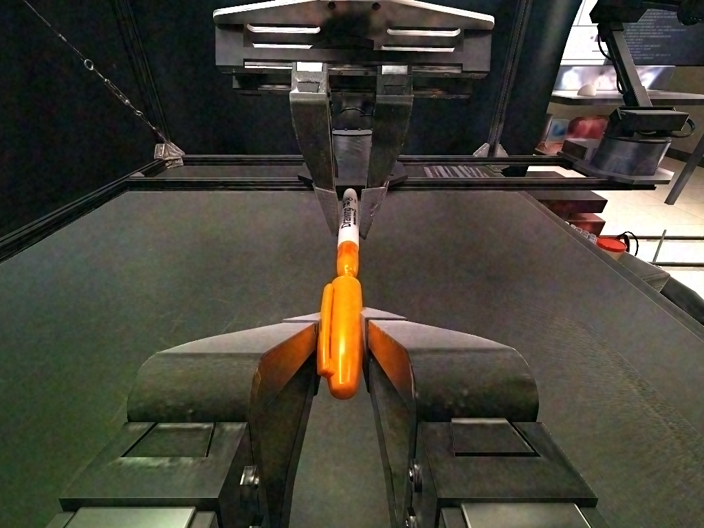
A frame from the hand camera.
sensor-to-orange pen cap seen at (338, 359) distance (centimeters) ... 9.3
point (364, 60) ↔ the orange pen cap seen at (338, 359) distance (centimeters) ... 16.0
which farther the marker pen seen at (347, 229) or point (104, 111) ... point (104, 111)
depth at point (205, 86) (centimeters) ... 66.4
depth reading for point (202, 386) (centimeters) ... 5.0
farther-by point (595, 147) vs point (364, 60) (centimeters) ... 48.5
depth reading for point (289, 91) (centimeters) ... 19.7
